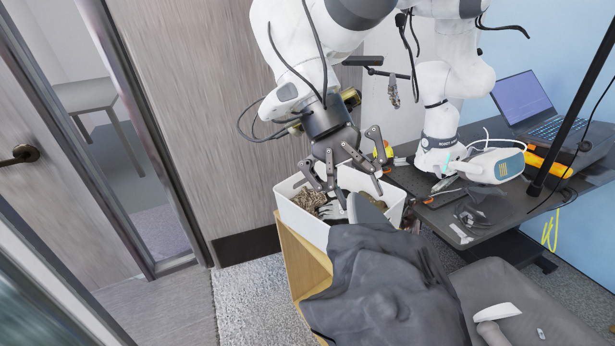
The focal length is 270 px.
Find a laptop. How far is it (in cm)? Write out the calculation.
Position in the image: (513, 98)
Edge pixels: (508, 76), (535, 124)
Size in the image = sqrt((535 - 508)**2 + (124 - 76)**2) = 55 px
True size ~ 23.7 cm
Depth = focal length * true size / size in the image = 270 * 23.7 / 55 = 116.3 cm
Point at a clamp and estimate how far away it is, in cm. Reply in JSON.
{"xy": [413, 228], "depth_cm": 102.7}
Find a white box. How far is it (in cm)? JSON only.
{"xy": [286, 191], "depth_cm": 104.3}
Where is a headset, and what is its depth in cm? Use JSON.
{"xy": [507, 164], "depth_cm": 79.9}
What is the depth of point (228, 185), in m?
1.404
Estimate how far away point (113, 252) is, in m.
1.569
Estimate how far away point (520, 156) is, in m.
0.824
